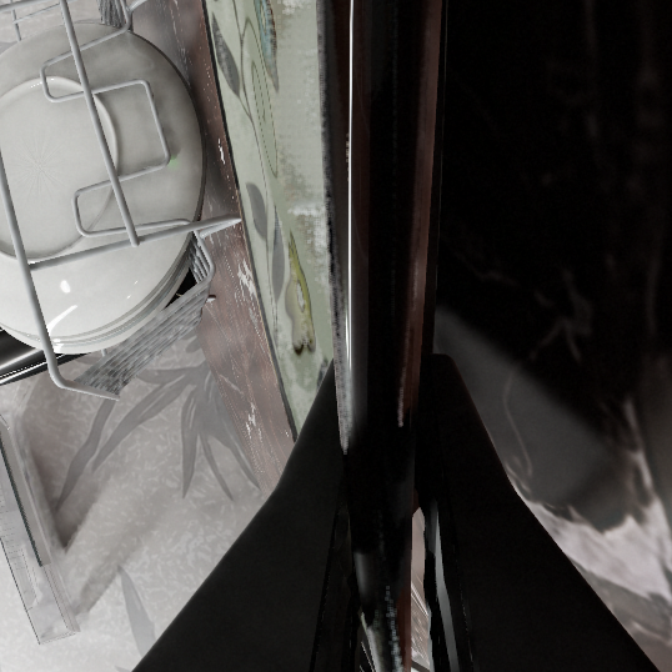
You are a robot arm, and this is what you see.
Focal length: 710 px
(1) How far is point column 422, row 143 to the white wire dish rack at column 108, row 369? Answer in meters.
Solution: 0.393 meters
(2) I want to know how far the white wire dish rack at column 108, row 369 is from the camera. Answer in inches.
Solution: 15.9 inches
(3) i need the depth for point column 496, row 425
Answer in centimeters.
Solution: 16.8 centimeters
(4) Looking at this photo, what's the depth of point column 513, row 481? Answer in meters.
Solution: 0.171 meters
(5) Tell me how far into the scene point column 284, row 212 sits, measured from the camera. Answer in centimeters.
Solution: 20.2 centimeters
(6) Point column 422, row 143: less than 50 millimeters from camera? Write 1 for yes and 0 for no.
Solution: 1
